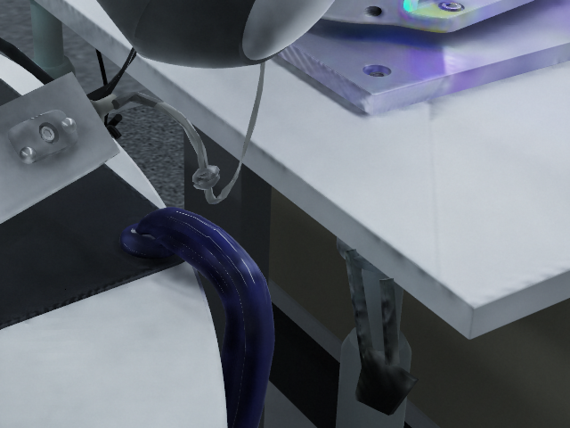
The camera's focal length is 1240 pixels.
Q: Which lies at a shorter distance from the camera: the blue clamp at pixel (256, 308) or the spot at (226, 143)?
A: blue clamp at pixel (256, 308)
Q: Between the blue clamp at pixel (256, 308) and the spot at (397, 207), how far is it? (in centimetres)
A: 9.8
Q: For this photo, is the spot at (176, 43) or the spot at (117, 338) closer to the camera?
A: spot at (176, 43)
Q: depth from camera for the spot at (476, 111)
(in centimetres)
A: 73.8
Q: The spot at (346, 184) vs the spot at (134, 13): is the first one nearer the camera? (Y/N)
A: N.
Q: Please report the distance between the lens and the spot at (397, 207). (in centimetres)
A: 64.1
